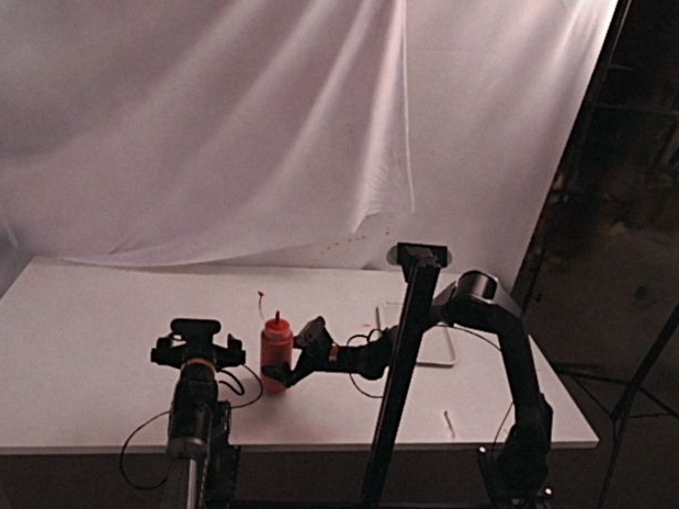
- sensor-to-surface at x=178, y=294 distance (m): 1.37
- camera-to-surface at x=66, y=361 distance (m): 1.10
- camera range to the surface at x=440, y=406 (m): 1.10
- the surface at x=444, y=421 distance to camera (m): 1.06
